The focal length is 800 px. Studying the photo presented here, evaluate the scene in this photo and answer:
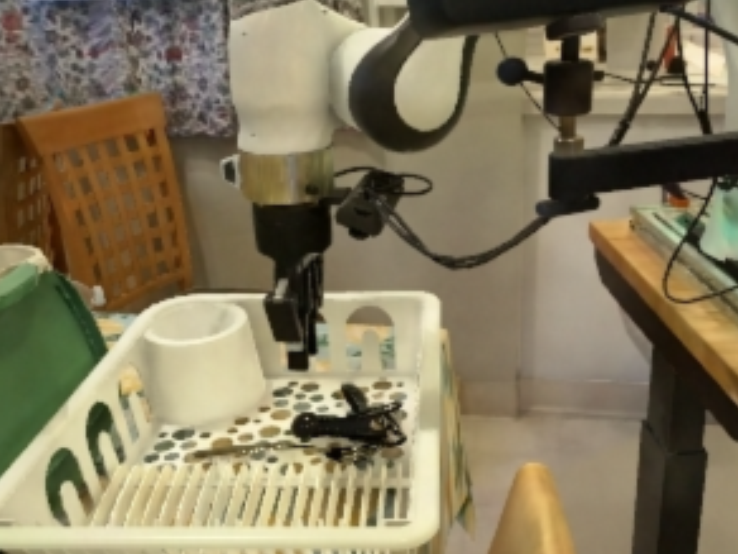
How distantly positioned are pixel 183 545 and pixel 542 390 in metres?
1.805

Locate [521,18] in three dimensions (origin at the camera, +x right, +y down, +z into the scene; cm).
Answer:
(7.5, -12.6, 38.9)

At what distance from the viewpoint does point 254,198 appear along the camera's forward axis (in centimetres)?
74.8

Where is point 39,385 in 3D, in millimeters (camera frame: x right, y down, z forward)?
(-327, 108, 821)

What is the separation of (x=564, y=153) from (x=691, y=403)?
72.6 centimetres

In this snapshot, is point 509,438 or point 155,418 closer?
point 155,418

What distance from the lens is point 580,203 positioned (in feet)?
1.514

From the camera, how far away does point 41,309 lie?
799 millimetres

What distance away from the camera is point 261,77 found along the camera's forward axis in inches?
27.50

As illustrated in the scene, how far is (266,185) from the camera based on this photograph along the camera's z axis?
735 mm

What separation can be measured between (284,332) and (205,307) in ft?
0.779

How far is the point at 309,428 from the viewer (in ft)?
2.816

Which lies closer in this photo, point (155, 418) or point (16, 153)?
point (155, 418)

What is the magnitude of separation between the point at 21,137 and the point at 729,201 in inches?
58.18

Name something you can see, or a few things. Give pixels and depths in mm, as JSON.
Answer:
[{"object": "white plastic container", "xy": [216, 375], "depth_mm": 899}]

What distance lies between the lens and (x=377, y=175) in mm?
797

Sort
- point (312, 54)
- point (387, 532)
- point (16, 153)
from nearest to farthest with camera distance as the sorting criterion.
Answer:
point (387, 532) → point (312, 54) → point (16, 153)

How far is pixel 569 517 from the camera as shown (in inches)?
73.75
